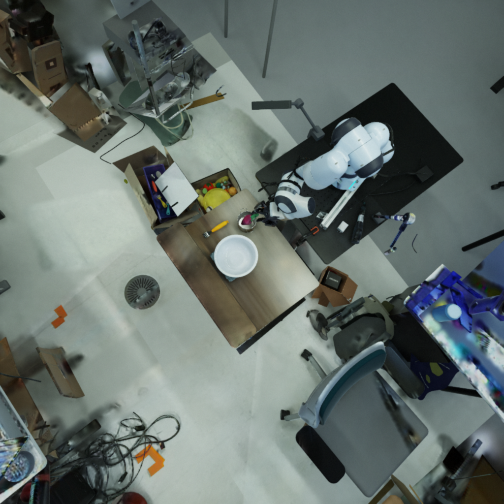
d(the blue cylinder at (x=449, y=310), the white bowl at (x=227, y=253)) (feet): 3
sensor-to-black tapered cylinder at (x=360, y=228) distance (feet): 6
